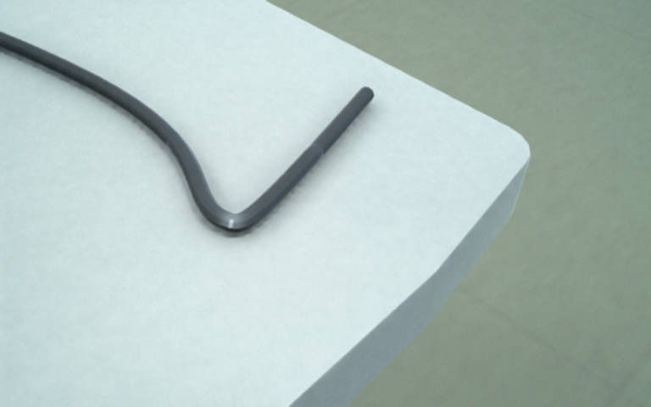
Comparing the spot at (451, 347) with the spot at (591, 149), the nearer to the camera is the spot at (451, 347).
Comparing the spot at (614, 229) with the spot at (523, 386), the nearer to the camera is the spot at (523, 386).
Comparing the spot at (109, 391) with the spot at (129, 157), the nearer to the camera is the spot at (109, 391).
